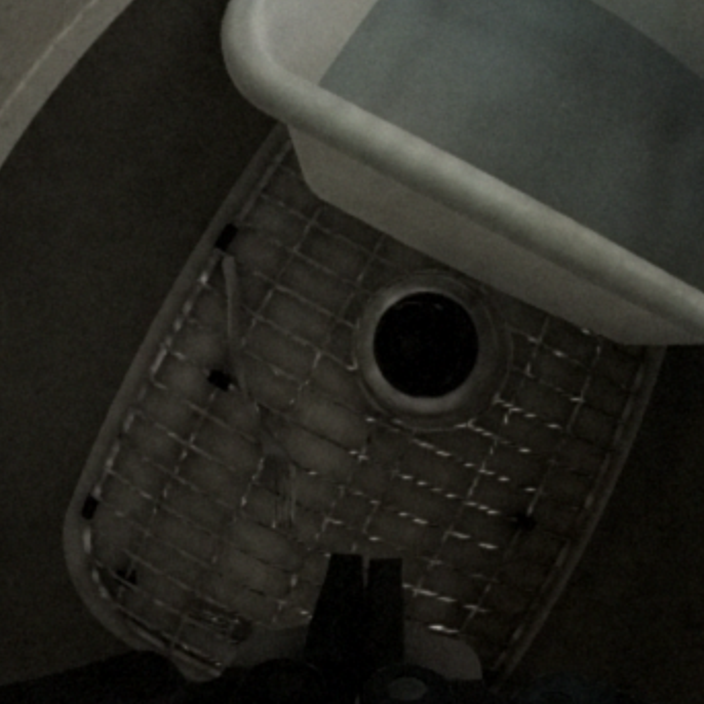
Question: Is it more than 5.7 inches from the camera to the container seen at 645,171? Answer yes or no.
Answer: yes

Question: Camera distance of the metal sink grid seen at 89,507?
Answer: 12.2 inches

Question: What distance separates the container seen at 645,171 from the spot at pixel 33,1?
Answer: 14.8 inches

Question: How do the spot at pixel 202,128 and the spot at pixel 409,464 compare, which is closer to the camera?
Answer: the spot at pixel 202,128

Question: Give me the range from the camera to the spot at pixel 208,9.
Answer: 6.8 inches

